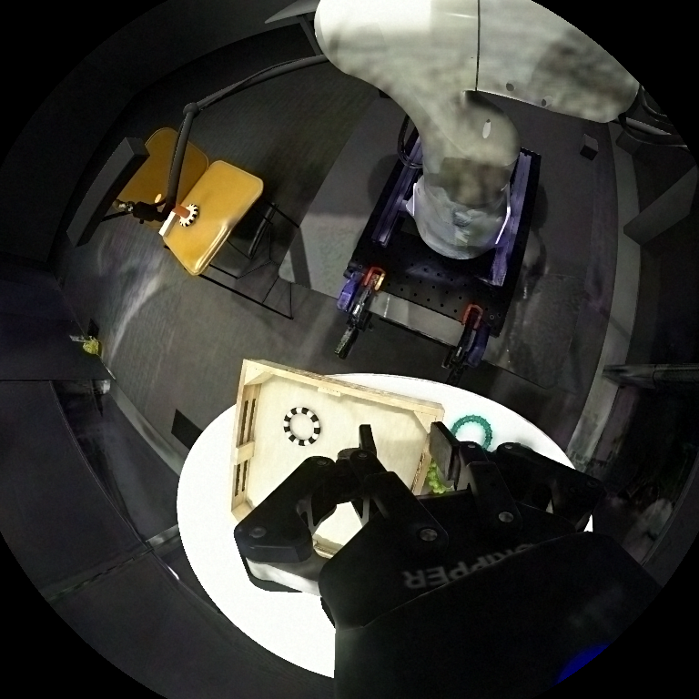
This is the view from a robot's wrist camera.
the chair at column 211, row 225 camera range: 0.873 metres.
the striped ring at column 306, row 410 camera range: 0.388 metres.
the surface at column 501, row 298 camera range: 0.418 metres.
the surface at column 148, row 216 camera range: 0.272 metres.
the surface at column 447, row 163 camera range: 0.214 metres.
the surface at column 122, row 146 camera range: 0.163 metres.
